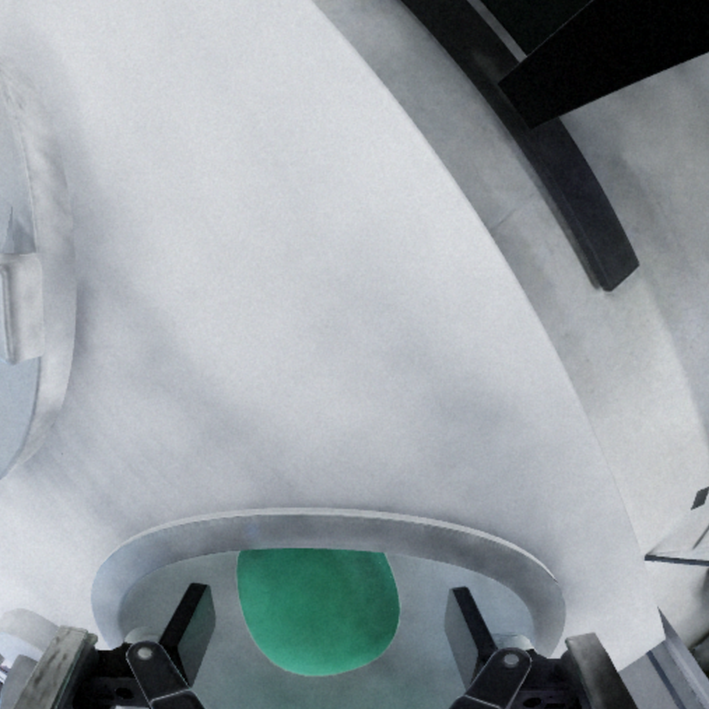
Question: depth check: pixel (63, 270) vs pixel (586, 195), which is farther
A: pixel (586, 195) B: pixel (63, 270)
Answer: A

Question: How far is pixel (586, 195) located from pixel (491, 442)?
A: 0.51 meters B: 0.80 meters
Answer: A

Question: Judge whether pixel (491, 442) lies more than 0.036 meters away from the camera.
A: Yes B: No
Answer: A

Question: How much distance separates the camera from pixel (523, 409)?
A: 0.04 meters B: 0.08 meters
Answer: B

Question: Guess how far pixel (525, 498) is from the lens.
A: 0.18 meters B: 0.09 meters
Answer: B

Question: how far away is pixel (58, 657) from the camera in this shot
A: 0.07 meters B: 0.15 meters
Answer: A

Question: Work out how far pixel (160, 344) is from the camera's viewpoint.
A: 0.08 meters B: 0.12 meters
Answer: A

